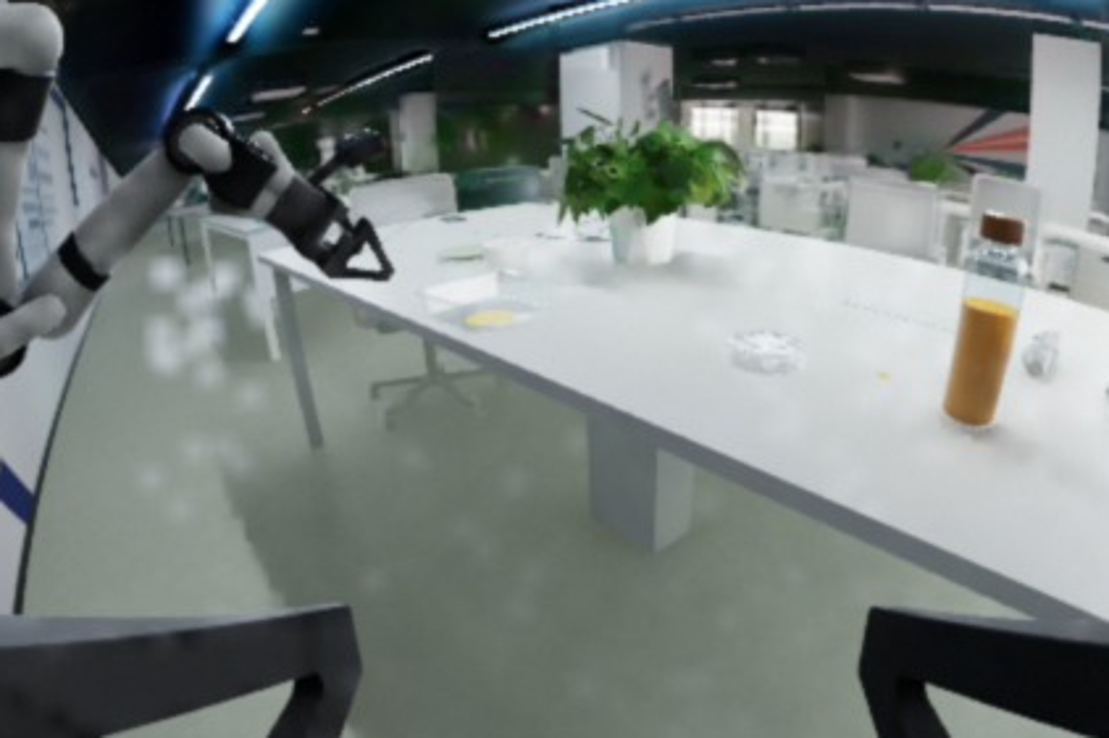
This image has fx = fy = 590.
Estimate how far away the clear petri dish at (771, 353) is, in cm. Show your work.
Actual size ~ 9.8 cm
Edge pixels: (725, 353), (806, 353)
Size in the image = 806 - 725 = 81 px
Depth = focal length * actual size / size in the image = 590 * 9.8 / 81 = 71.4 cm
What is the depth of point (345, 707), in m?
0.084
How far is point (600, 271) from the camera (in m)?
1.171
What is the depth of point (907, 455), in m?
0.505
